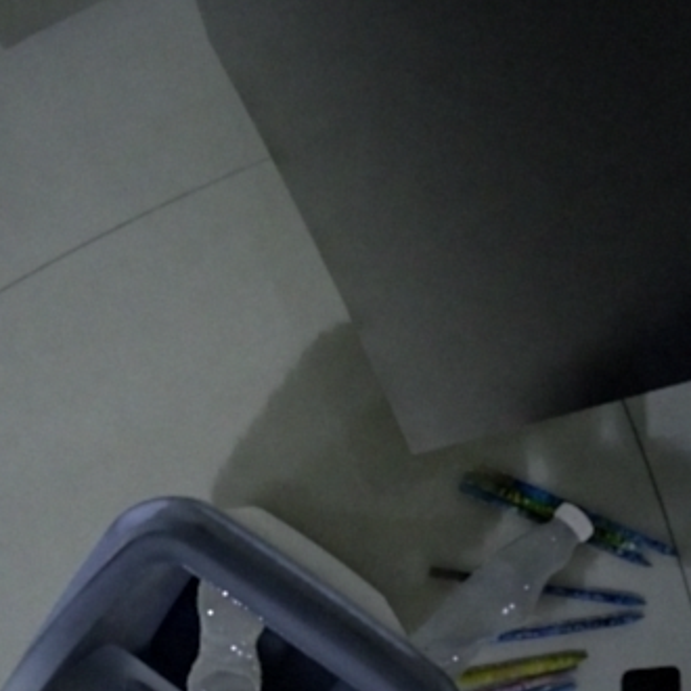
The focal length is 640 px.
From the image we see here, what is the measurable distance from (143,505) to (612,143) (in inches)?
8.31

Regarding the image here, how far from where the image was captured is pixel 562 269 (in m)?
0.12

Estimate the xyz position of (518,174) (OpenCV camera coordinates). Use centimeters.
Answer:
(3.3, -3.4, 11.8)

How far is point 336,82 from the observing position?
21.1 centimetres

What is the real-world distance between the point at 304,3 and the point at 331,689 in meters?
0.43

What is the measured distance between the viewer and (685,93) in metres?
0.06

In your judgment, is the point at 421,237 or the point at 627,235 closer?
the point at 627,235

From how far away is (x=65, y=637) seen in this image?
17.3 cm

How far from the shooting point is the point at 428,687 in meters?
0.22

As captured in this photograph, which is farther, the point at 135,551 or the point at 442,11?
the point at 135,551

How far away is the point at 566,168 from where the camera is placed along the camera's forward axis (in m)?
0.10

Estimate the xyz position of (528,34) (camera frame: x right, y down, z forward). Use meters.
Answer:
(0.029, -0.050, 0.090)

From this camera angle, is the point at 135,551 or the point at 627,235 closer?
the point at 627,235

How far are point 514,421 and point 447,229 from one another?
60 mm

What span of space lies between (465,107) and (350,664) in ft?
0.60

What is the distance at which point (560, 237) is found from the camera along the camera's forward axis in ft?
0.37

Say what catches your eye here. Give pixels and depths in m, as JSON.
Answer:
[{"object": "clear bottle", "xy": [472, 622], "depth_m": 0.398}]

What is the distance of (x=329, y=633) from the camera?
21.3cm
